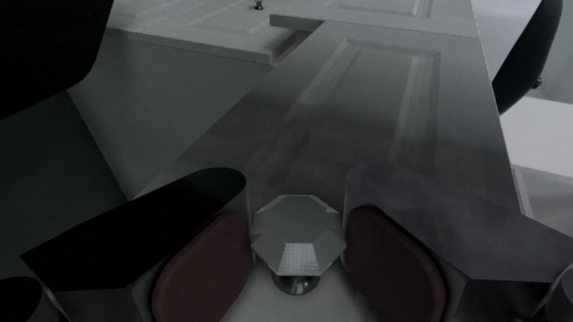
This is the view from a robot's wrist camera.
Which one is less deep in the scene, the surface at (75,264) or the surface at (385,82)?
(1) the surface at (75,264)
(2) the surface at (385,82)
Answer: (1) the surface at (75,264)
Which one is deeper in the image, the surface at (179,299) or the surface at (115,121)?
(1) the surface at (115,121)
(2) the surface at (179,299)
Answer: (1) the surface at (115,121)
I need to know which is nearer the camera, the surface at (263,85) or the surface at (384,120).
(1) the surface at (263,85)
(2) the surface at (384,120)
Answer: (2) the surface at (384,120)
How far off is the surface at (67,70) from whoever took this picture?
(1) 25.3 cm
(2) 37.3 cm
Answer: (2) 37.3 cm
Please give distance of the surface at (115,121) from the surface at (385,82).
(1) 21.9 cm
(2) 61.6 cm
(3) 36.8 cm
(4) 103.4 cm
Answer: (2) 61.6 cm
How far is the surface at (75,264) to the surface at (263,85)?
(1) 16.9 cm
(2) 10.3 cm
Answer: (1) 16.9 cm
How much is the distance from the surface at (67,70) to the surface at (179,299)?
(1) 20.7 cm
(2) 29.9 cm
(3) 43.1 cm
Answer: (3) 43.1 cm
